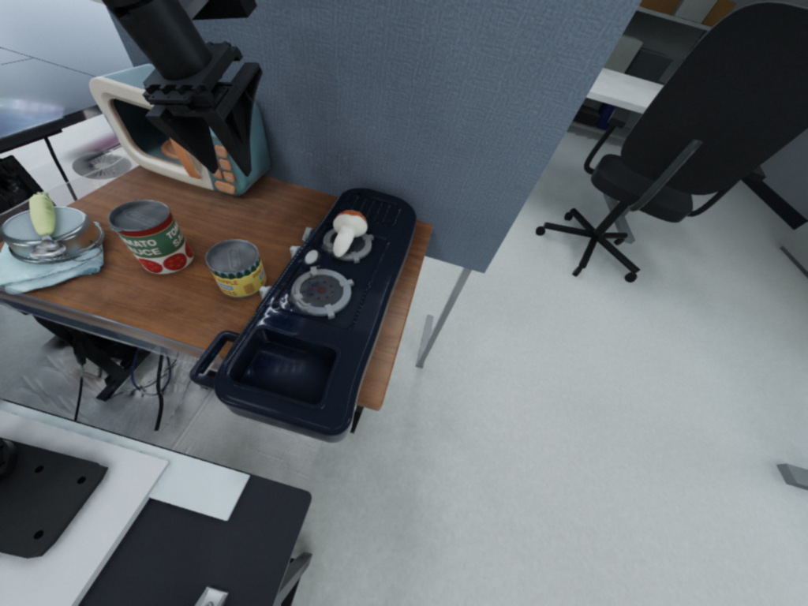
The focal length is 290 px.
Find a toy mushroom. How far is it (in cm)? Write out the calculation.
Position in the image: (343, 222)
Edges: (334, 241), (361, 213)
Span in pixels = sqrt((361 - 334)^2 + (241 - 213)^2) = 39 px
Actual span: about 6.0 cm
Depth = focal length * actual span / span in pixels = 290 * 6.0 / 39 = 44.6 cm
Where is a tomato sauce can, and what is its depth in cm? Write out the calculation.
Position in the image: (140, 223)
Edges: (132, 252), (173, 217)
Span in pixels = sqrt((173 - 132)^2 + (252 - 217)^2) = 54 px
Actual span: about 7.3 cm
Depth = focal length * actual span / span in pixels = 290 * 7.3 / 54 = 39.2 cm
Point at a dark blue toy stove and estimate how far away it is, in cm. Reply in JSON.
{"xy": [282, 344], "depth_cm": 37.6}
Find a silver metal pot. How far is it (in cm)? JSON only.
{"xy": [21, 230], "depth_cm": 37.9}
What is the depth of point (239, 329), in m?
0.40
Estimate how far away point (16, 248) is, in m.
0.38
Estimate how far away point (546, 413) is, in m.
1.13
